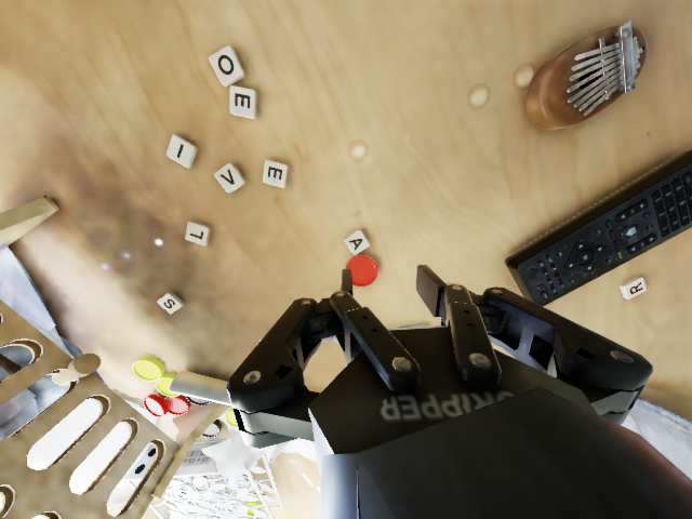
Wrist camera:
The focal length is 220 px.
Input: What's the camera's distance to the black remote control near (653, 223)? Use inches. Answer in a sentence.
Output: The distance between the lens and the black remote control near (653, 223) is 7.1 inches.
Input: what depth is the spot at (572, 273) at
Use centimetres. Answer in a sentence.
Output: From the viewpoint of this photo, the spot at (572, 273) is 19.6 centimetres away.
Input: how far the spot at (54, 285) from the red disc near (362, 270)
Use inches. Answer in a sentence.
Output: The distance of the spot at (54, 285) from the red disc near (362, 270) is about 12.3 inches.
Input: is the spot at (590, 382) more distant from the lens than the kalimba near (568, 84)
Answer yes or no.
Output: No.
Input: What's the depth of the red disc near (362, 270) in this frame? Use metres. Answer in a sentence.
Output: Relative to the camera, the red disc near (362, 270) sits at a depth of 0.217 metres.
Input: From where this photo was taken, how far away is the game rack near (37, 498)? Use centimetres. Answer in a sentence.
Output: The estimated depth of the game rack near (37, 498) from the camera is 15.2 centimetres.
